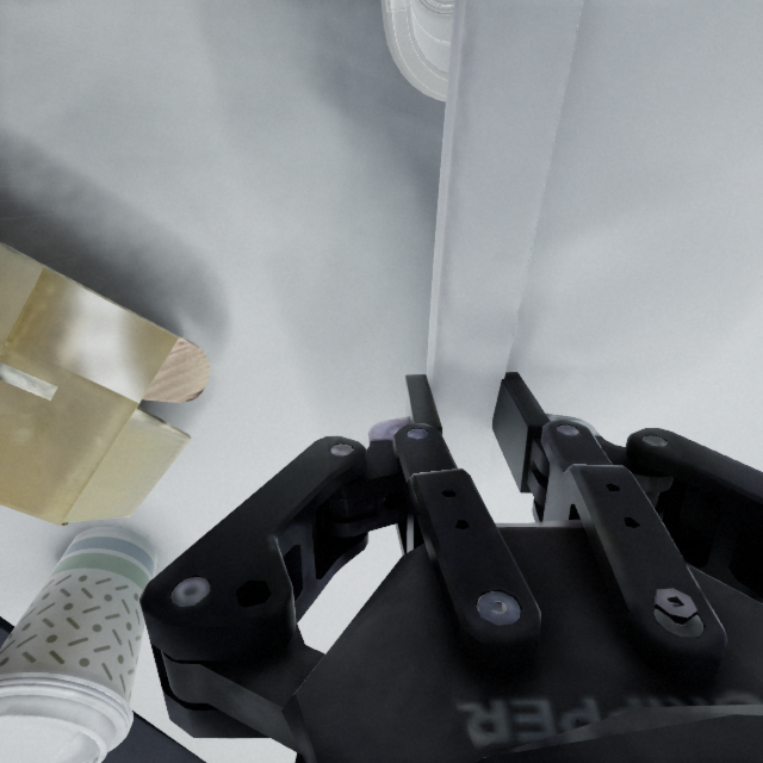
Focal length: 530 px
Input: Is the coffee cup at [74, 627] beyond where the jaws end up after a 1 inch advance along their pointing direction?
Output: Yes.
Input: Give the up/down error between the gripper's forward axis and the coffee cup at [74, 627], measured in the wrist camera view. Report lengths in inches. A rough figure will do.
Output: Down by 7 inches.
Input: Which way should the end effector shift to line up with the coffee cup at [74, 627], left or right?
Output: Left.
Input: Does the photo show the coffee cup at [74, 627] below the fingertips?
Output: Yes.
